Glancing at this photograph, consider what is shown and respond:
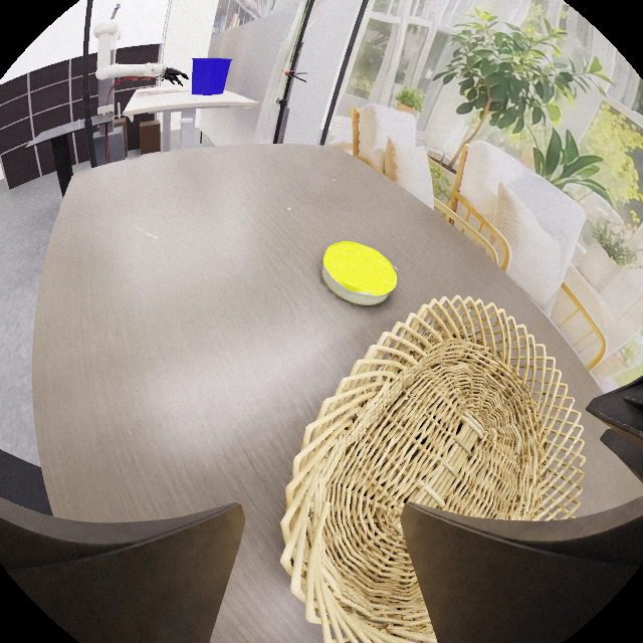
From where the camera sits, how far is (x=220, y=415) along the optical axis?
0.191 metres

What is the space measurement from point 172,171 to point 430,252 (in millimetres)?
490

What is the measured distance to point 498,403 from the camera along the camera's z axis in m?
0.245

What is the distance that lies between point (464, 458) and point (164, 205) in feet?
1.577

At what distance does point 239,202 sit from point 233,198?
1.6cm

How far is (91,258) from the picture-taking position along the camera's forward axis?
0.246 m

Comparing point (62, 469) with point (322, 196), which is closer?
point (62, 469)

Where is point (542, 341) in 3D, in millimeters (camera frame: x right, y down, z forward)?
(376, 33, 367)

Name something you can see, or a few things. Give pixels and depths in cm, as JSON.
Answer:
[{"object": "round yellow container", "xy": [355, 272], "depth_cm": 30.4}, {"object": "tan wicker basket", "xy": [332, 564], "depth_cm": 12.6}, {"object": "blue bin", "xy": [203, 68], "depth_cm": 101.0}]

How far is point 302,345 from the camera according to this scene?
0.250 metres

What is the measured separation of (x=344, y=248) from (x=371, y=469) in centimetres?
24.8

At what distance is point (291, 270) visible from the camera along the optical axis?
310mm

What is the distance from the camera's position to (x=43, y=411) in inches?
5.41

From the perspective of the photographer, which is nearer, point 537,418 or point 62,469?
point 62,469

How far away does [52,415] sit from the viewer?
0.459 feet

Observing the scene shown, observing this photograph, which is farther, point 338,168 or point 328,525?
point 338,168

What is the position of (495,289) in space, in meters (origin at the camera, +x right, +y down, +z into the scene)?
(0.306, -0.055, 0.418)

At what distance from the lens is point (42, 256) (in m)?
1.037
